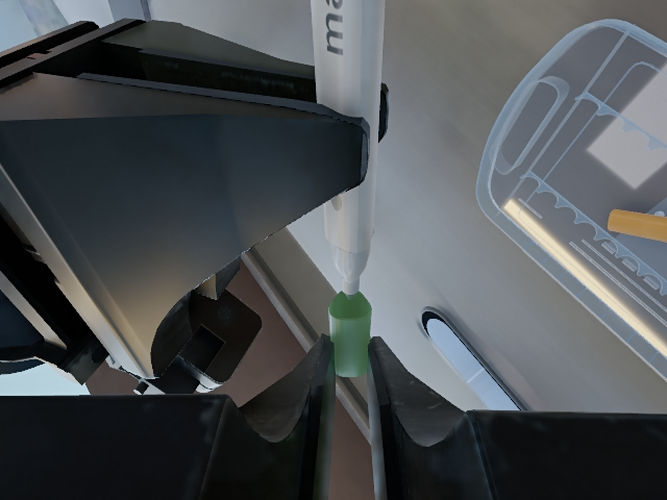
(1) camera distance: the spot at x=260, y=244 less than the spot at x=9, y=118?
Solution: no
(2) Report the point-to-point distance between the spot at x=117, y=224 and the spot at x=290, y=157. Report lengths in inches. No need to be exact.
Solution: 2
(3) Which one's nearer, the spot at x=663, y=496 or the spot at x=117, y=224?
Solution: spot at x=663, y=496
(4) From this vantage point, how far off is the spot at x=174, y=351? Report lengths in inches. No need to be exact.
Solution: 6
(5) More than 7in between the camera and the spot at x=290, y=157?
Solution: no
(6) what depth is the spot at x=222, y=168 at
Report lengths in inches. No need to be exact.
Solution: 3
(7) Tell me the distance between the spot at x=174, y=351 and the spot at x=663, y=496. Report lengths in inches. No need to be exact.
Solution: 6
